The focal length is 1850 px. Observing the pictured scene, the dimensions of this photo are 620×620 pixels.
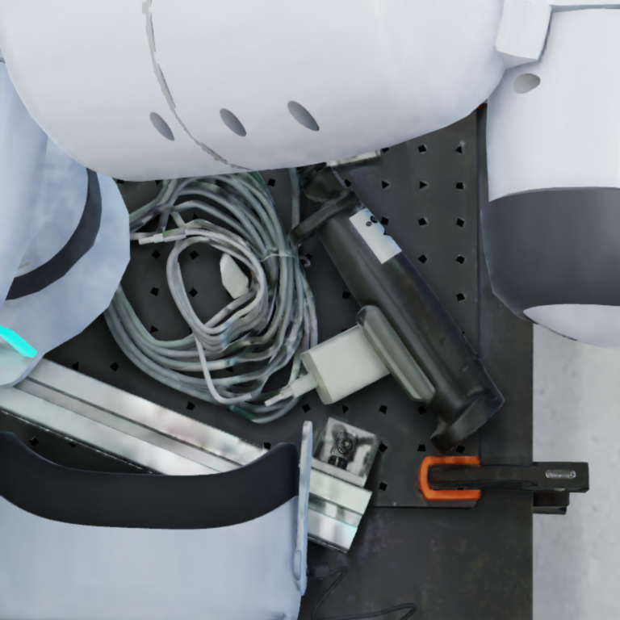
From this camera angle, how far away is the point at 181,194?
1218mm

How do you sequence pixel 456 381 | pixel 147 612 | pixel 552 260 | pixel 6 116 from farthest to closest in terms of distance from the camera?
pixel 456 381
pixel 147 612
pixel 6 116
pixel 552 260

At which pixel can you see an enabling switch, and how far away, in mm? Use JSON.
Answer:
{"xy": [387, 283], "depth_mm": 1175}

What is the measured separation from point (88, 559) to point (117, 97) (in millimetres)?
424

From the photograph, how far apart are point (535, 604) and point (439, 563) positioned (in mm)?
735

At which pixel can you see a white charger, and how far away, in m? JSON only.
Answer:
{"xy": [343, 359], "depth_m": 1.185}

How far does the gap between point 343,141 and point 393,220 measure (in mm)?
573

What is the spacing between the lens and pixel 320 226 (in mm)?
1184

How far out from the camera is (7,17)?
0.718m

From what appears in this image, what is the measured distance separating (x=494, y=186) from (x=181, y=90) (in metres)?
0.119

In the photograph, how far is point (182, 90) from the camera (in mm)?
668

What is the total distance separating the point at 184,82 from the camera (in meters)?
0.666

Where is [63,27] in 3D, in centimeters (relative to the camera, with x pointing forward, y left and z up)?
(69.6, 9.3, 10.6)

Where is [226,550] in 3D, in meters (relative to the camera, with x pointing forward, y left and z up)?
(1.053, 0.048, -0.137)

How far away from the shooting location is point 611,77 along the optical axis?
63.6 cm

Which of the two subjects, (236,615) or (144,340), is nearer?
(236,615)

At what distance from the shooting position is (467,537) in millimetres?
1205

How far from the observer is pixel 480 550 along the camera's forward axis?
1.203 metres

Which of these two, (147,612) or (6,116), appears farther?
(147,612)
